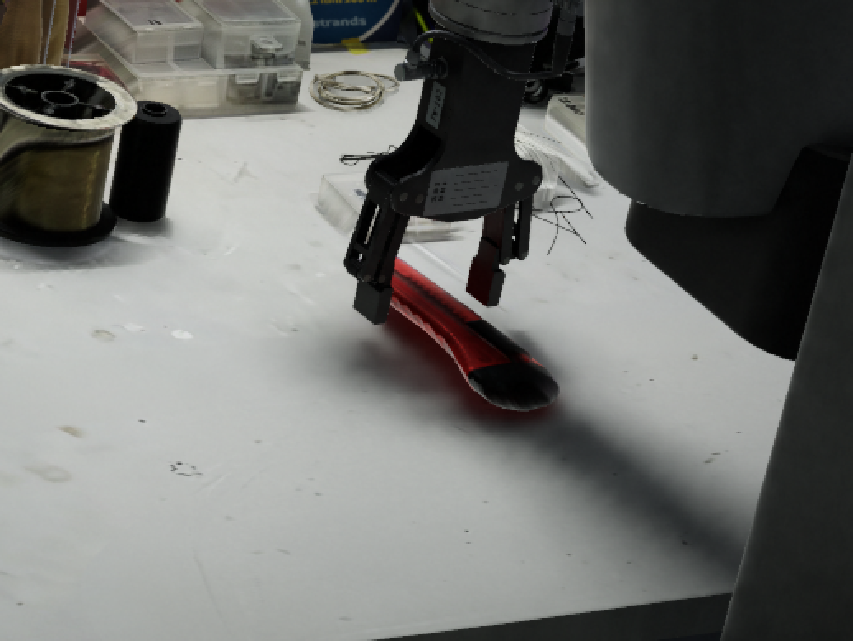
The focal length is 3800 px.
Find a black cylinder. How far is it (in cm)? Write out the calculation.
Position in the image: (140, 135)
Endpoints: (134, 222), (156, 102)
Size in the image = sqrt((156 - 134)^2 + (222 - 102)^2) = 122 px
Physical size: about 6.1 cm
Depth = focal length * physical size / size in the image = 3800 * 6.1 / 122 = 190.0 cm
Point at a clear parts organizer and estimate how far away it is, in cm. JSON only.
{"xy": [219, 86], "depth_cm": 203.7}
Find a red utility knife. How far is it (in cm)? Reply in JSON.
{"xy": [488, 356], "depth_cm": 178.5}
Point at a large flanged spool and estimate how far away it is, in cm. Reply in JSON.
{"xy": [28, 198], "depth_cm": 185.9}
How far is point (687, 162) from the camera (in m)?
1.474
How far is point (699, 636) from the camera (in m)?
2.598
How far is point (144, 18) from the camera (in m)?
2.036
